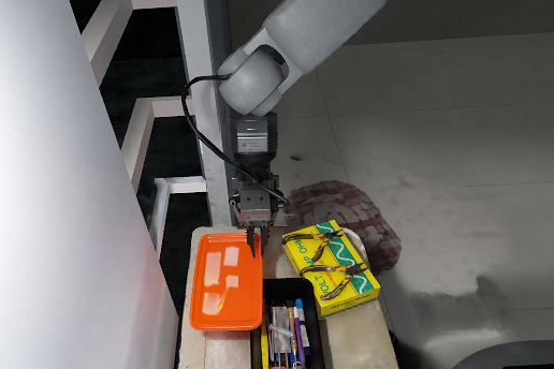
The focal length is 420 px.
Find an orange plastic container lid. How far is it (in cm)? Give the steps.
Position in the image: (221, 264)
Opposite edges: (193, 281), (263, 281)
Apparent size = 263 - 193 = 70 px
Physical size: about 12.0 cm
Distance = focal length * physical size / apparent size = 420 * 12.0 / 70 = 72.0 cm
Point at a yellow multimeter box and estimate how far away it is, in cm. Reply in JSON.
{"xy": [364, 283], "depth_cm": 78.1}
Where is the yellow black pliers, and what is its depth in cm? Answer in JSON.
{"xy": [350, 272], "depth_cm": 78.7}
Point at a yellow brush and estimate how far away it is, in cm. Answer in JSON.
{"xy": [265, 364], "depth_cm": 70.8}
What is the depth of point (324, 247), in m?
0.83
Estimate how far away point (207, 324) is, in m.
0.67
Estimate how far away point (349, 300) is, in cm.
77.0
